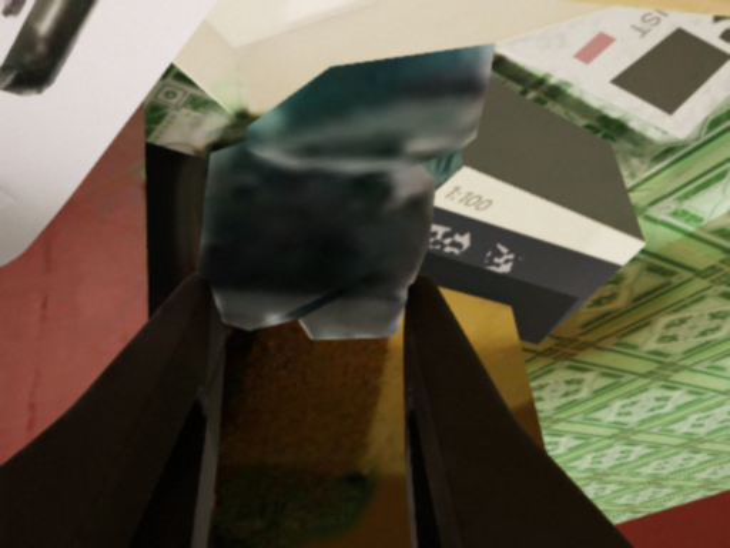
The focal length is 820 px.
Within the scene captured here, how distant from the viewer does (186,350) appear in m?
0.09

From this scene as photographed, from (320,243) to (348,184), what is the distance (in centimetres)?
1.0

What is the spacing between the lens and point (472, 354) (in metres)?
0.09

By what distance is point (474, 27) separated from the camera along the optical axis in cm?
58.9

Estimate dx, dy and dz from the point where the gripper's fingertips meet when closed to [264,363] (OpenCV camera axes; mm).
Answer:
(-80, 73, 596)

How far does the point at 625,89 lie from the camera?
2.622 ft

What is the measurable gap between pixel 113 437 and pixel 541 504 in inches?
1.46

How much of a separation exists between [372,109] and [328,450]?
62.4cm

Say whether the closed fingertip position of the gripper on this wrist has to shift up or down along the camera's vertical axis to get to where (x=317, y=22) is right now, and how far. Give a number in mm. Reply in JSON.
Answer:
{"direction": "up", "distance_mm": 199}

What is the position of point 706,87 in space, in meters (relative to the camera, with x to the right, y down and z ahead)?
(0.341, -0.186, 0.816)

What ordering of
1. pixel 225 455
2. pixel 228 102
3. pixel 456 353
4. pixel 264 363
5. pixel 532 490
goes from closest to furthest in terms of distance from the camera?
pixel 532 490 → pixel 456 353 → pixel 228 102 → pixel 225 455 → pixel 264 363

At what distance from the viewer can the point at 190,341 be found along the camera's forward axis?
0.301 ft

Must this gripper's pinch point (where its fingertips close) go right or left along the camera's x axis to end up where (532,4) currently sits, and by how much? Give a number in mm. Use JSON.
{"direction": "right", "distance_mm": 126}

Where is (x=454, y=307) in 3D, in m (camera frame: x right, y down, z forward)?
(0.087, 0.033, 0.800)

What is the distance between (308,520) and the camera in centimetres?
64.9

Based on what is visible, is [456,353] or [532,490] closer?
[532,490]

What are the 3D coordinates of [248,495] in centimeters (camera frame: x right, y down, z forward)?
(-9.3, 17.7, 65.1)

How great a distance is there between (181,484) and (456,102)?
2.20 inches

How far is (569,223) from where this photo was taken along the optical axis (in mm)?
724

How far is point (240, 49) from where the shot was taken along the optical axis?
2.112 ft

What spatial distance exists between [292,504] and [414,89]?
2.017 ft

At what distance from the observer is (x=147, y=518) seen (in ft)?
0.32

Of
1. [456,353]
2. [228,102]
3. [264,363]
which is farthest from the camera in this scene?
[264,363]

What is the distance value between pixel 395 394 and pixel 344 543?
0.438ft

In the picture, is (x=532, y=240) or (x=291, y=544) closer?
(x=291, y=544)

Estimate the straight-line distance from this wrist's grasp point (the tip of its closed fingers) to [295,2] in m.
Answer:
0.55

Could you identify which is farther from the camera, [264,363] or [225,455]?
[264,363]
